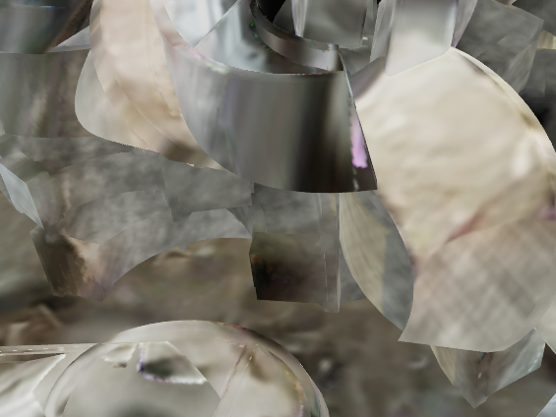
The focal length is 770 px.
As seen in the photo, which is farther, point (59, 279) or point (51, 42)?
point (59, 279)

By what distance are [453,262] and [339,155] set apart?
0.034 metres

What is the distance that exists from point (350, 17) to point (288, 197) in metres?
0.064

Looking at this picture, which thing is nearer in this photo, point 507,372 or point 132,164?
point 507,372

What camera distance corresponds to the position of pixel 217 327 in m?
0.232

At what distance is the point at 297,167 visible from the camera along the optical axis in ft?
0.574

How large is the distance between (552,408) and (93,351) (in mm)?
130

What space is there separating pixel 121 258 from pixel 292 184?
0.118m

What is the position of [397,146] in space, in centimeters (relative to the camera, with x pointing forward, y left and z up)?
(18.1, -2.8, 1.5)

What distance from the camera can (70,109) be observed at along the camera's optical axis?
0.823 feet

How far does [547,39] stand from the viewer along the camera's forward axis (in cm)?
31.8

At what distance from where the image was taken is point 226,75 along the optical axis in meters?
0.179

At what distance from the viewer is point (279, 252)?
216 mm

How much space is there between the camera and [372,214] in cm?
21.1

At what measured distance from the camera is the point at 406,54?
19.2cm

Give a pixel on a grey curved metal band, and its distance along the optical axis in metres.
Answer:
(227, 94), 0.179 metres

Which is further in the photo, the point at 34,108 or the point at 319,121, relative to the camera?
the point at 34,108

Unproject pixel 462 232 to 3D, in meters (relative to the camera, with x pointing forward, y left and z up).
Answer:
(0.170, -0.041, -0.005)
